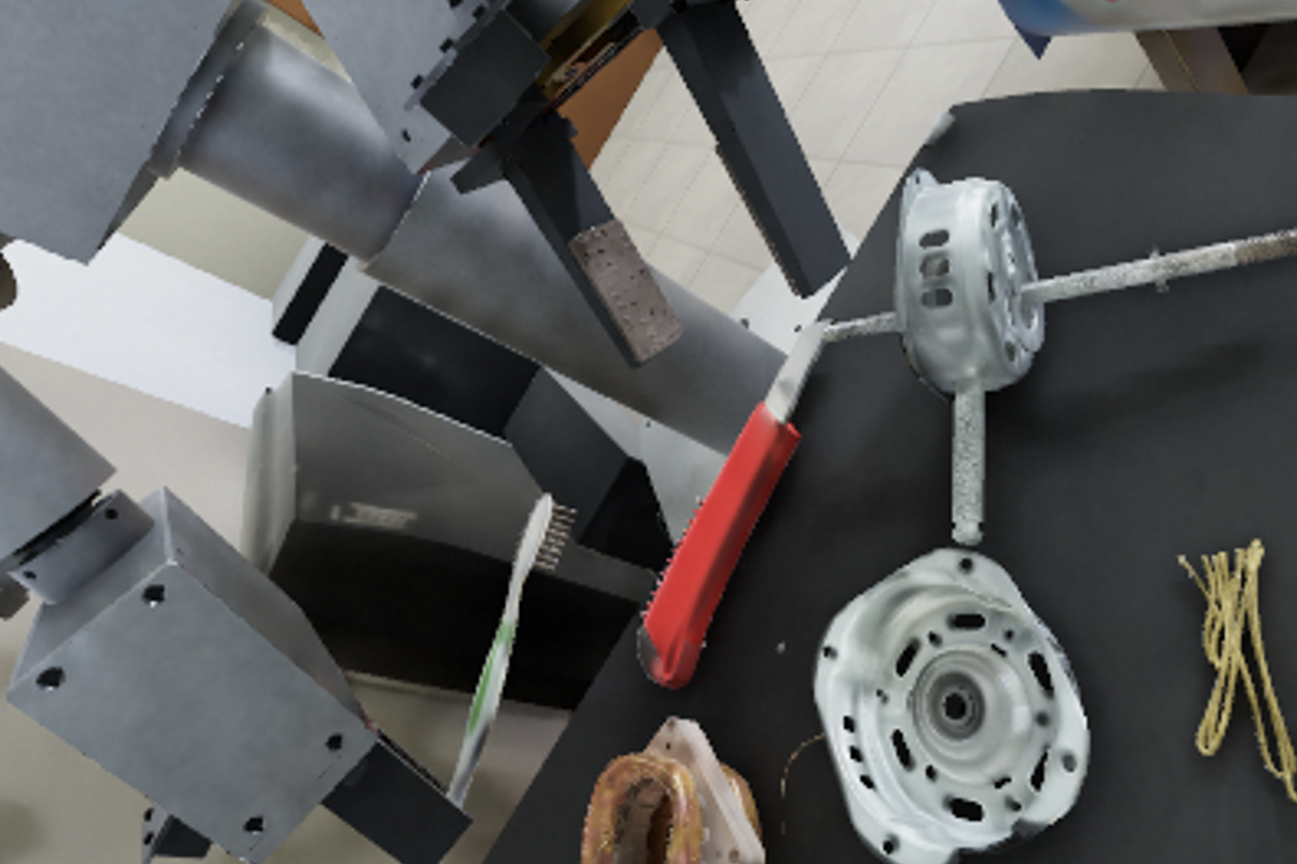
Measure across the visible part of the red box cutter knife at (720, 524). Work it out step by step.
True size ≈ 19.1 cm
Endpoints: (650, 679), (812, 325)
Size in the image = sqrt((812 - 650)^2 + (679 - 325)^2) = 389 px
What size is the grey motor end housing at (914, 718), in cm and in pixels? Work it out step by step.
True size ≈ 8.6 cm
Endpoints: (827, 747), (1070, 667)
Size in the image = sqrt((1070 - 827)^2 + (747 - 667)^2) = 256 px
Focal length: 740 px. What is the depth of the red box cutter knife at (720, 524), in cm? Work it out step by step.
Distance = focal length * true size / size in the image = 740 * 19.1 / 389 = 36.3 cm
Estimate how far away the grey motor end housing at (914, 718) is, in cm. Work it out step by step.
Distance = focal length * true size / size in the image = 740 * 8.6 / 256 = 24.9 cm
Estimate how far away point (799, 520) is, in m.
0.35
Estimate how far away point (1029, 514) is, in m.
0.27
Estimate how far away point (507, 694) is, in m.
1.11
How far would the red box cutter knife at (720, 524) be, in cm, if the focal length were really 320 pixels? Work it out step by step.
Distance = focal length * true size / size in the image = 320 * 19.1 / 389 = 15.7 cm
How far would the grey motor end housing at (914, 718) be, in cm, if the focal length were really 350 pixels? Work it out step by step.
Distance = focal length * true size / size in the image = 350 * 8.6 / 256 = 11.8 cm
